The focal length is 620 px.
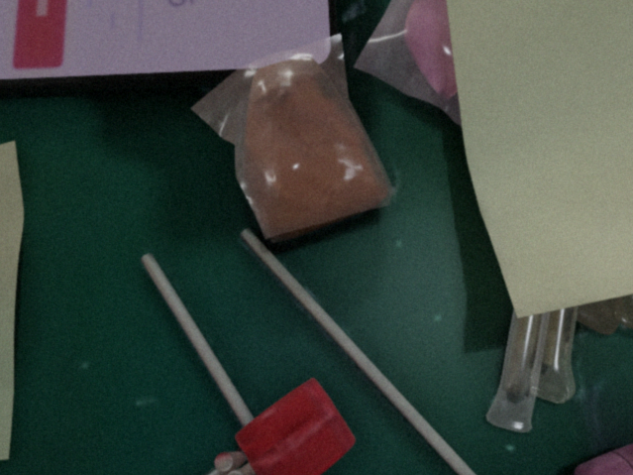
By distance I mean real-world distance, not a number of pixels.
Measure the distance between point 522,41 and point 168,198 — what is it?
14.8 centimetres

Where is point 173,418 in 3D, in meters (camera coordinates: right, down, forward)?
(-0.050, 0.064, 0.224)

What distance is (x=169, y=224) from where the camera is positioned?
0.793 ft

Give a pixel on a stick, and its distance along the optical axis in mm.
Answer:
[208,354], 224 mm

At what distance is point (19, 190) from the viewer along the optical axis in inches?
9.67

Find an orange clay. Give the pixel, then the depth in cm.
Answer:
[321,156], 21.7 cm

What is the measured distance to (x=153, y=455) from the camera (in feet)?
0.727

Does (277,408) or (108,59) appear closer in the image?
(277,408)

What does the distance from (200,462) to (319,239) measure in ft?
0.293

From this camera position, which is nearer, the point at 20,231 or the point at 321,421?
the point at 321,421

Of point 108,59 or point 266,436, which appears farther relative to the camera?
point 108,59

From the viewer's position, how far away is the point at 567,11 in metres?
0.234

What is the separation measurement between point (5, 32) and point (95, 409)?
151 mm

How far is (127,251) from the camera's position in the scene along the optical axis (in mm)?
240

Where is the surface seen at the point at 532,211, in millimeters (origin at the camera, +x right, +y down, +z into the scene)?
(74, -9, 209)

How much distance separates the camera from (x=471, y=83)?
0.740 feet

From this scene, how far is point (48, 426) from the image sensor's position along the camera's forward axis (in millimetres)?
226

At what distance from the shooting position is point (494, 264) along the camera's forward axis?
231mm

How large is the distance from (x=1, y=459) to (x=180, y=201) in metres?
0.108
